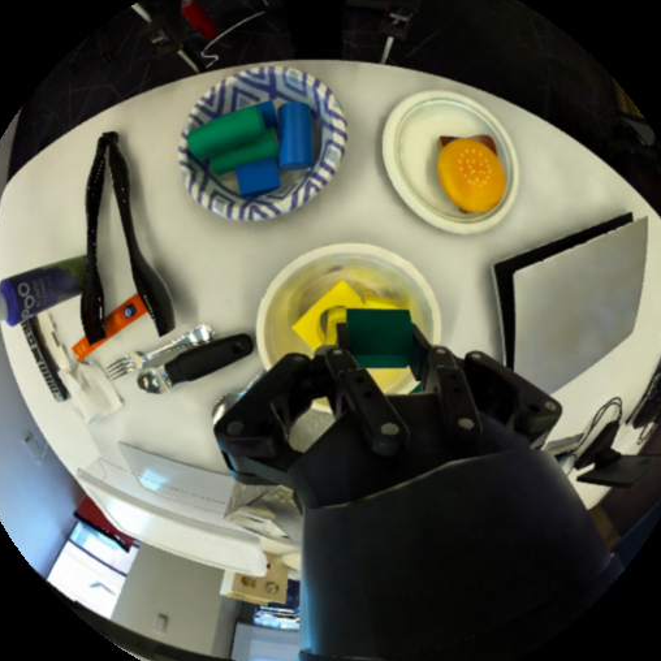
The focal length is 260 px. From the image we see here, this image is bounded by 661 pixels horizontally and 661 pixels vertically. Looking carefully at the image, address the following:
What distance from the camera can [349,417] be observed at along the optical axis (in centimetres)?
8.7

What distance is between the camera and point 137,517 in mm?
260

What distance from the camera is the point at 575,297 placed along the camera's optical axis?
8.35 inches

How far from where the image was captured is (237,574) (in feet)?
1.322

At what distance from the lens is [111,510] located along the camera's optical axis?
0.269 metres

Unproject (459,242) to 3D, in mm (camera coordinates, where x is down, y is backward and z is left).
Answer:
(-90, -236, -133)

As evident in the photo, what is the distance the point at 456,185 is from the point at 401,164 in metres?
0.054

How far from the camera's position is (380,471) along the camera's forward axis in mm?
65

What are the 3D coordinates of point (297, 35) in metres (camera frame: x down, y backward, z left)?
(-0.394, -0.187, 0.044)

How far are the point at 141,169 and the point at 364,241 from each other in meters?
0.265

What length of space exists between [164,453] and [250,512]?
28.9 cm

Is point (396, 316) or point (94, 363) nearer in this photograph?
point (396, 316)

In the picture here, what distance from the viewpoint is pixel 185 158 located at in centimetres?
17.1

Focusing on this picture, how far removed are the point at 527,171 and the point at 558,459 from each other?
2.057 ft

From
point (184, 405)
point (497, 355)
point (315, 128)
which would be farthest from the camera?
point (184, 405)

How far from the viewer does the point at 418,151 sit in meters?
0.201

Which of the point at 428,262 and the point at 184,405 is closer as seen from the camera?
the point at 428,262
